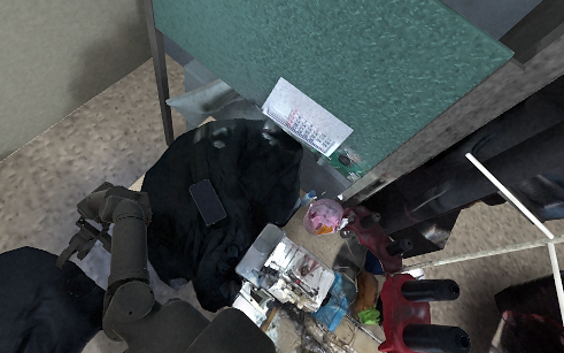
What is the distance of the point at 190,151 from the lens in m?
1.249

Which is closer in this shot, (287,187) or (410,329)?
(410,329)

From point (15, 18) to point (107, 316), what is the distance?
138.6cm

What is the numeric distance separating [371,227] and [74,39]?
5.701ft

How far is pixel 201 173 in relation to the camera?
1.208m

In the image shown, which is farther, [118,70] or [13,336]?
[118,70]

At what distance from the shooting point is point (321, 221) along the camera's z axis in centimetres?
115.5

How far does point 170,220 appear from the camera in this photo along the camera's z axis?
1139 mm

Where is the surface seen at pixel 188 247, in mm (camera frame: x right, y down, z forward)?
(-320, 242, 1127)

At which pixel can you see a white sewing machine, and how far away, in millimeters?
(275, 270), 1064 millimeters

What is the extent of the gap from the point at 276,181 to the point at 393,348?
2.218 feet

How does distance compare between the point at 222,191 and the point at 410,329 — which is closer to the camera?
the point at 410,329

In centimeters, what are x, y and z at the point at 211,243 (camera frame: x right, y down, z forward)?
(-24.1, 22.7, 112.6)

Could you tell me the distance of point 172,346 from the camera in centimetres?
69.1

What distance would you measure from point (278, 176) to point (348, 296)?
52.2 cm

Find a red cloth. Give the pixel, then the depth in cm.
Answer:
[404, 314], 110.1 cm

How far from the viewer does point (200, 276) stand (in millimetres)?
1101

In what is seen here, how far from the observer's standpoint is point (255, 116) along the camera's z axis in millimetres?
1498

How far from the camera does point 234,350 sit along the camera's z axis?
0.598 meters
